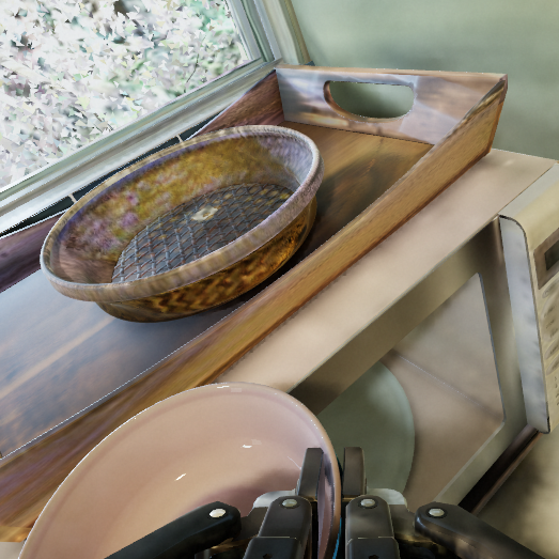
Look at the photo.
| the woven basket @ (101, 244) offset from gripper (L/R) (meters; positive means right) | -0.24 |
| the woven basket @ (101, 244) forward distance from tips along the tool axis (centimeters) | 32 |
